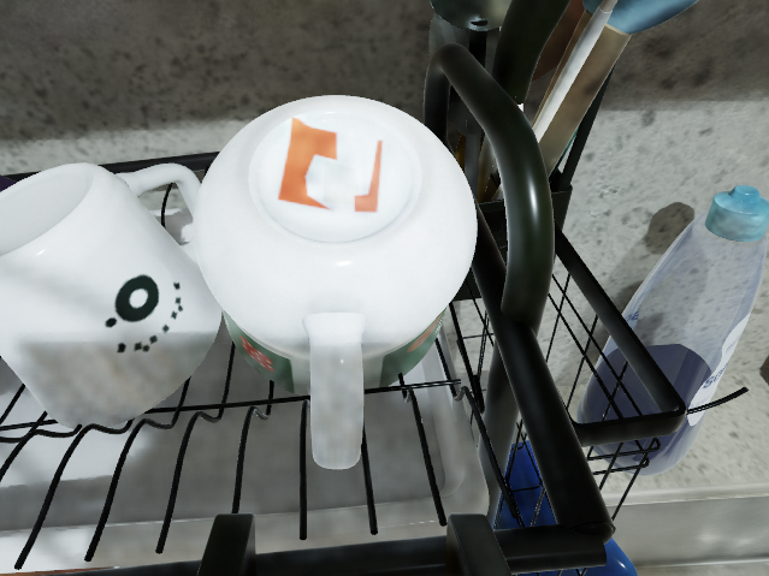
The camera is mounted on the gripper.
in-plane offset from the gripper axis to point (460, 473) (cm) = 5.3 to the right / 6.1 down
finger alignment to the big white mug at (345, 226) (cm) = 0.3 to the right / 5.0 up
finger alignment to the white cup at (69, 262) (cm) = 9.9 to the left / 3.6 up
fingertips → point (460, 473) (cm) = 13.5
